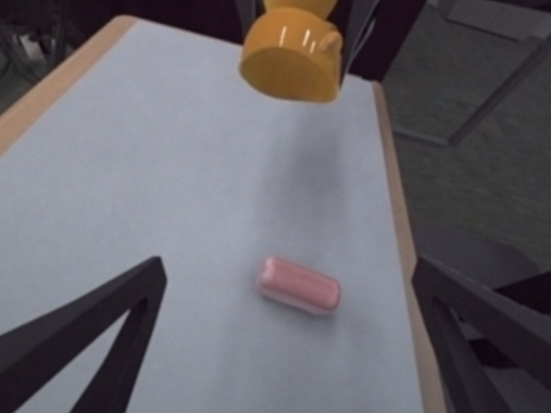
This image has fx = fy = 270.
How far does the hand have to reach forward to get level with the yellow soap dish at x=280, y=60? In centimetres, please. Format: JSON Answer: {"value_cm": 18.4}
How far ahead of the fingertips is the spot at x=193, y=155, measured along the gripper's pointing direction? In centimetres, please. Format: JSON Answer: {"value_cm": 27.1}
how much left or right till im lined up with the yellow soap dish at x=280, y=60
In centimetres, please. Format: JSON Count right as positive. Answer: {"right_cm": -0.5}
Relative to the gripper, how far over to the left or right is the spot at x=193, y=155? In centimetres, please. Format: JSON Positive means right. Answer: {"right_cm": -12.8}
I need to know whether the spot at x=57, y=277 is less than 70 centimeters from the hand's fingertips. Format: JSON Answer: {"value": true}
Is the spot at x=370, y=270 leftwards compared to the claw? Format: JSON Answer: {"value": false}
